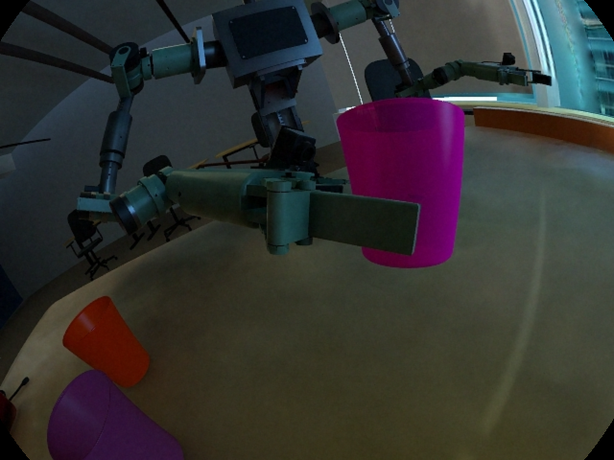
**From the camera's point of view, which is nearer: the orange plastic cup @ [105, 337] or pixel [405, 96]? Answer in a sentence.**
Between pixel [405, 96] and the orange plastic cup @ [105, 337], the nearer to the camera turns out to be the orange plastic cup @ [105, 337].

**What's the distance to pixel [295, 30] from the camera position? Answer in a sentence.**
Measured from the camera, pixel [295, 30] is 548 mm away.

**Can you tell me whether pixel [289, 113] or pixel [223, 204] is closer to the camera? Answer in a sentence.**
Comparing pixel [289, 113] with pixel [223, 204], the nearer to the camera is pixel [223, 204].

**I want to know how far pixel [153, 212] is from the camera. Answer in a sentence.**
Pixel [153, 212] is at a depth of 290 mm.

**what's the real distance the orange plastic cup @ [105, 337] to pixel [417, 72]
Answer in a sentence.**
The straight-line distance between the orange plastic cup @ [105, 337] and pixel [417, 72] is 1948 mm.

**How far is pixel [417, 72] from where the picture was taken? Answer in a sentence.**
Along the camera's viewing axis, pixel [417, 72] is 1365 mm out.

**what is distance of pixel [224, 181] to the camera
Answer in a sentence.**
The depth at pixel [224, 181] is 165 mm.

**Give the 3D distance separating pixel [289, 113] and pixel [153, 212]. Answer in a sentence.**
The estimated distance from pixel [153, 212] to pixel [289, 113] is 766 mm.

